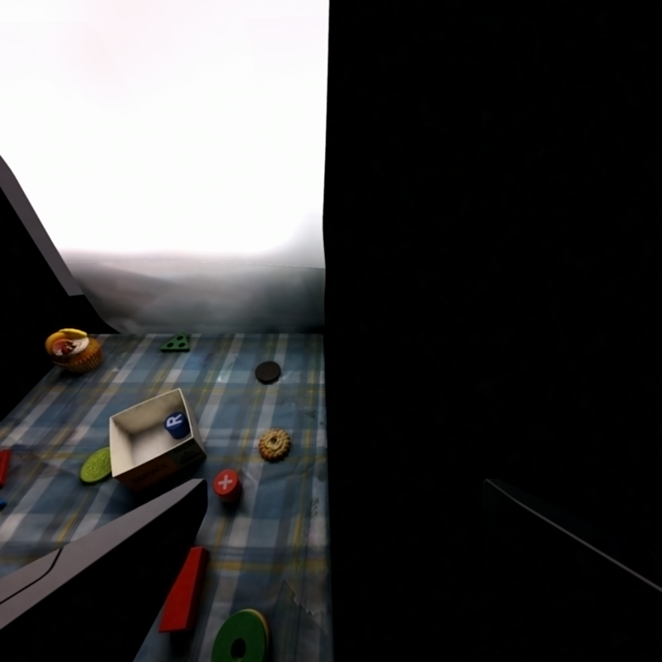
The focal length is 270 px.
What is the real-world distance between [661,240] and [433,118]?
342mm

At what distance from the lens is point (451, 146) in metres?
0.447

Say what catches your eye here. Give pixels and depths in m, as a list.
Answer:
- golden brown cookie (271, 446): 0.373 m
- light green round cookie (91, 467): 0.354 m
- open box (159, 457): 0.321 m
- dark brown round cookie (267, 372): 0.473 m
- cupcake (83, 348): 0.454 m

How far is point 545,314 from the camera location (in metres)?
0.447

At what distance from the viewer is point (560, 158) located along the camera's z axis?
0.371 meters

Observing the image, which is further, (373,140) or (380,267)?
(380,267)

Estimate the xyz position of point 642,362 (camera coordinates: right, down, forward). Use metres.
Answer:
(0.357, 0.036, 0.307)

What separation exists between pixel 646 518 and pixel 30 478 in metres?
0.746

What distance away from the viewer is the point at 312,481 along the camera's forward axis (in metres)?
0.350

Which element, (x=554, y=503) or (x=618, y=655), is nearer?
(x=618, y=655)

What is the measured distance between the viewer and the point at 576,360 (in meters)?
0.396

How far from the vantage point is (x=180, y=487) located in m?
0.077

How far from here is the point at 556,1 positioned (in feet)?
1.026

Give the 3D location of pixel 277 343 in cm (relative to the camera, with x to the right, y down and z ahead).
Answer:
(-10.6, 2.4, 53.5)

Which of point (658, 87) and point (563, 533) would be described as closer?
point (563, 533)

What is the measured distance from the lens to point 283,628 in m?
0.255

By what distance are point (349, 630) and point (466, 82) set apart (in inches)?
50.03

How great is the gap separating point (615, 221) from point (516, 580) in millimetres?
608
